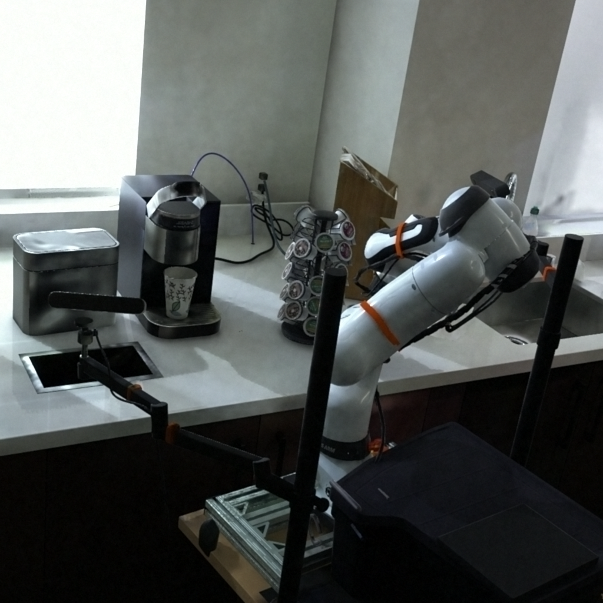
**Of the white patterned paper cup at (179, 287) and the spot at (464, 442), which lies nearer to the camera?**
the spot at (464, 442)

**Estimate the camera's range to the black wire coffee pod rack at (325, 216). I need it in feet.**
7.4 ft

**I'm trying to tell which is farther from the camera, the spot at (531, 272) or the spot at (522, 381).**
the spot at (522, 381)

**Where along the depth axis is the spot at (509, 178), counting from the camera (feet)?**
9.0 ft

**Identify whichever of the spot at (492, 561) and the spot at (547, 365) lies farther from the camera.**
the spot at (547, 365)

